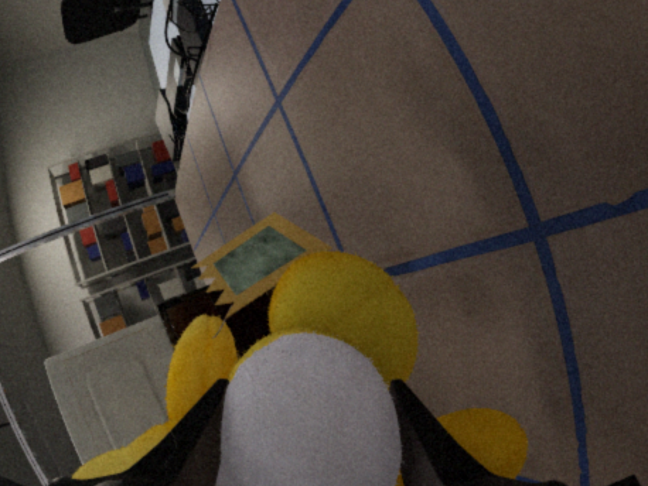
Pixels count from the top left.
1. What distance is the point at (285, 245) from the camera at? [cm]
From where the picture was taken, the point at (285, 245) is about 22.9 centimeters away.
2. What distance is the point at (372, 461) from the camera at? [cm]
From where the picture was taken, the point at (372, 461) is about 9.8 centimeters away.
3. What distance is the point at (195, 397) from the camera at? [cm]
From where the picture was taken, the point at (195, 397) is about 15.9 centimeters away.
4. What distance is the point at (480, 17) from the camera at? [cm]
From where the picture was taken, the point at (480, 17) is about 18.7 centimeters away.
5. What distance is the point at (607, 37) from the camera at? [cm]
From where the picture was taken, the point at (607, 37) is about 12.8 centimeters away.
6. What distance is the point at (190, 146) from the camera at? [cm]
From where the picture was taken, the point at (190, 146) is about 86.2 centimeters away.
